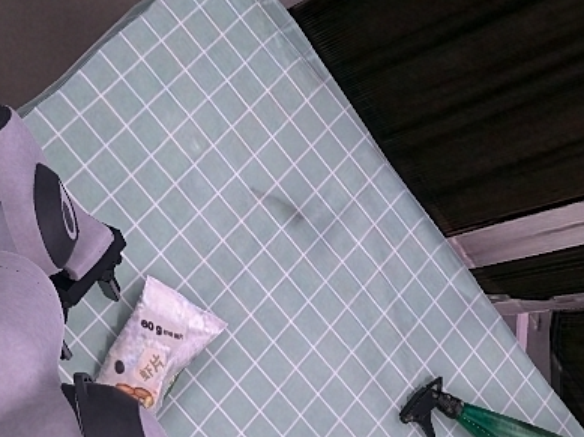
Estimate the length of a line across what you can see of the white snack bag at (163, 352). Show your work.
Physical span ≈ 8.9 cm
Edge pixels: (123, 328), (187, 366)
Span in the image = √((187 - 123)² + (366 - 328)²) = 74 px
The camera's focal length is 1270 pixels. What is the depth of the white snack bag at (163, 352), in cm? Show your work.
Depth = focal length · physical span / span in the image = 1270 · 8.9 / 74 = 152.7 cm
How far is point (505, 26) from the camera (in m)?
1.907
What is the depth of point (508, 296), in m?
2.561
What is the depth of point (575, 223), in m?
1.862
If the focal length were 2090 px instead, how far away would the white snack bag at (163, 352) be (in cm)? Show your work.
Depth = focal length · physical span / span in the image = 2090 · 8.9 / 74 = 251.4 cm
